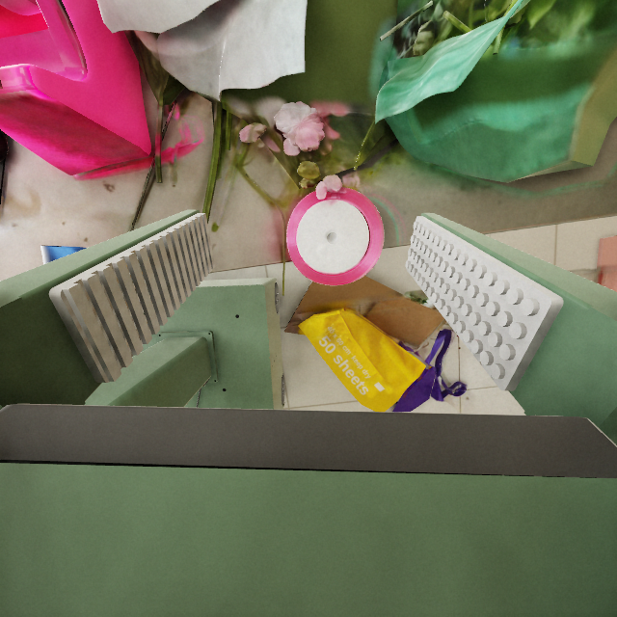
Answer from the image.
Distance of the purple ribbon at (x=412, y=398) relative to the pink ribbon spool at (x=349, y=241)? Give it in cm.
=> ~117.5 centimeters
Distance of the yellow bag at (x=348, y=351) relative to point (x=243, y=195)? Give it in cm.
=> ~88.6 centimeters
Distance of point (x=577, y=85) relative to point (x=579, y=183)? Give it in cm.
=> ~10.9 centimeters
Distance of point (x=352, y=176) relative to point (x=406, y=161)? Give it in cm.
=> ~4.7 centimeters
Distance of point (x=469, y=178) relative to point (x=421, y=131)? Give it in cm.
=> ~7.1 centimeters
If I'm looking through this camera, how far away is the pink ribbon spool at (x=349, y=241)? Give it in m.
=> ~0.216 meters
